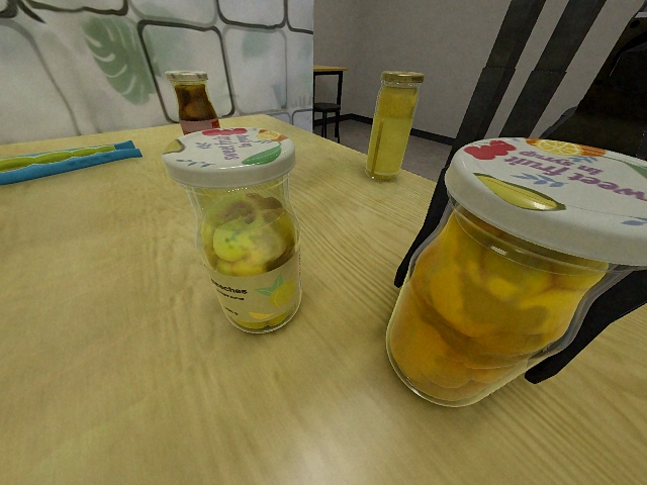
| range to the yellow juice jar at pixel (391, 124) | 31.9 cm |
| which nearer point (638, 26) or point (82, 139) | Point (638, 26) |
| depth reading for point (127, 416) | 12.8 cm |
